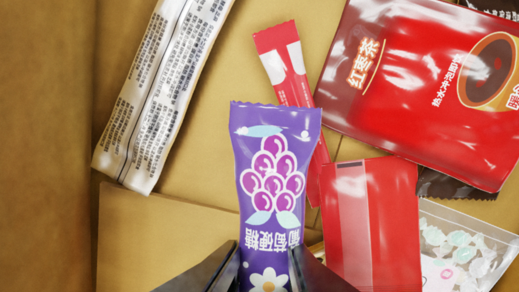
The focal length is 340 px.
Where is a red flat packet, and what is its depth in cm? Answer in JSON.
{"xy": [367, 248], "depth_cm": 18.9}
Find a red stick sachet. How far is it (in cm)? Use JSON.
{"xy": [284, 60], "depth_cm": 16.1}
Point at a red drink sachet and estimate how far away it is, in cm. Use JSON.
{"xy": [423, 70], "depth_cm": 15.5}
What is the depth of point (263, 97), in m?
0.18
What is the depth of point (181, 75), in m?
0.16
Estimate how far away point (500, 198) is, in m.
0.20
